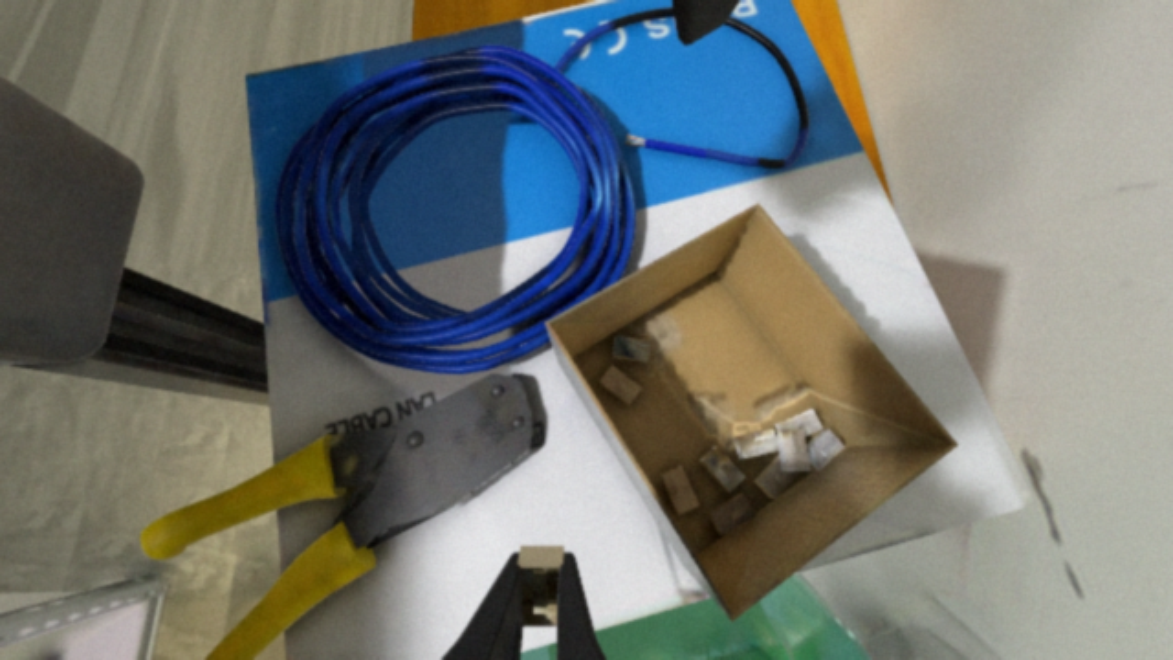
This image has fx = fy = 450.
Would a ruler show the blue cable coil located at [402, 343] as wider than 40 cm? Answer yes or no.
No

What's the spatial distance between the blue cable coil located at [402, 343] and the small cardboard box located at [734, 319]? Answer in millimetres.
I get 191 mm.

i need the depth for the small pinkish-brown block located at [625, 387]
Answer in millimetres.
The small pinkish-brown block located at [625, 387] sits about 248 mm away.

